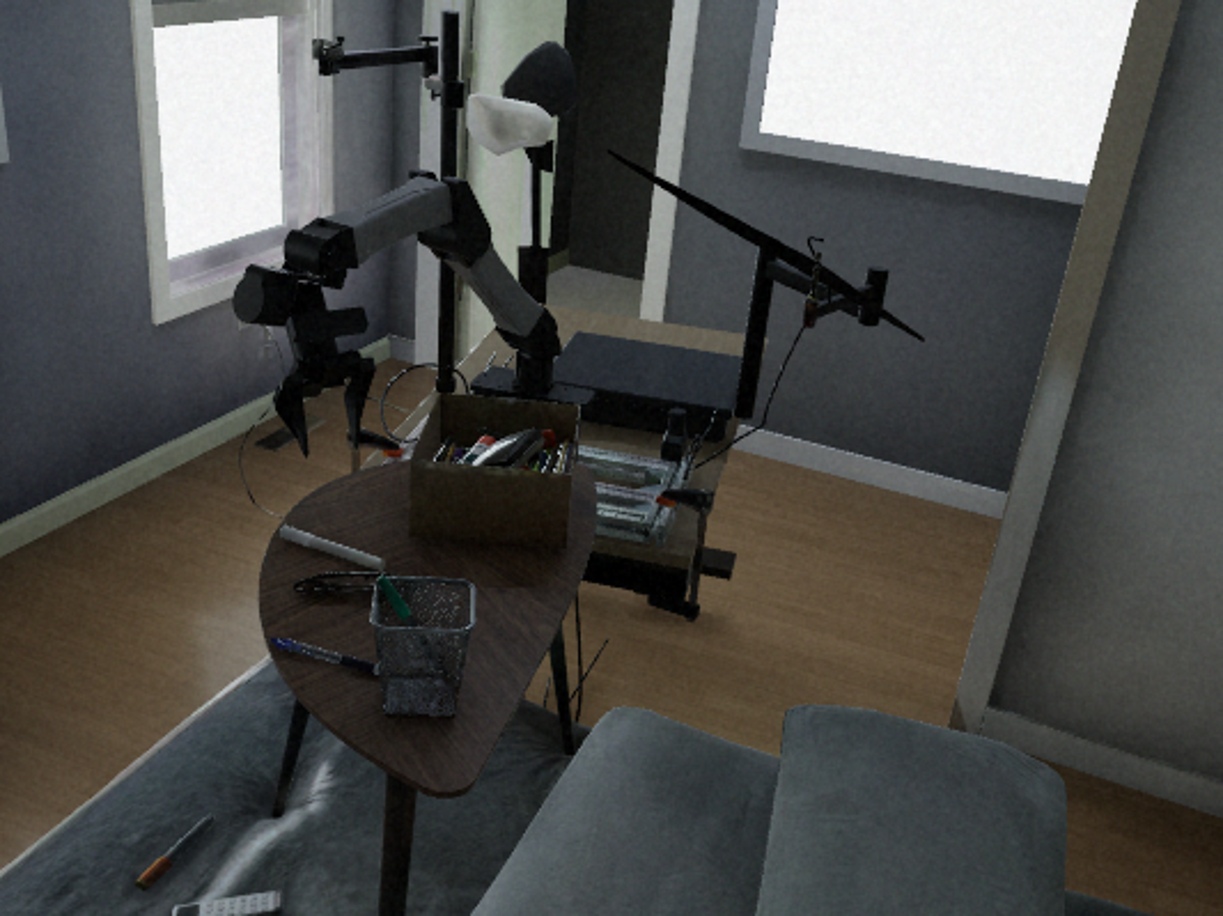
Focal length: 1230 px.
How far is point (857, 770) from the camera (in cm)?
148.9
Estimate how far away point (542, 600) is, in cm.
142.6
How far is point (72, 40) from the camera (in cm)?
302.1
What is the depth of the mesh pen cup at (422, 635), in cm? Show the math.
Real span ~ 13.6 cm
Endpoints: (422, 579), (422, 717)
Span in pixels = 717 - 579 = 138 px
Distance from the camera = focal length * real span / span in pixels = 1230 * 13.6 / 138 = 121.2 cm
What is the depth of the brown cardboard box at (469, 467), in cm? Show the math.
Real span ~ 19.9 cm
Endpoints: (411, 463), (573, 476)
Span in pixels = sqrt((573 - 411)**2 + (476 - 463)**2) = 163 px
Distance from the camera = focal length * real span / span in pixels = 1230 * 19.9 / 163 = 150.2 cm
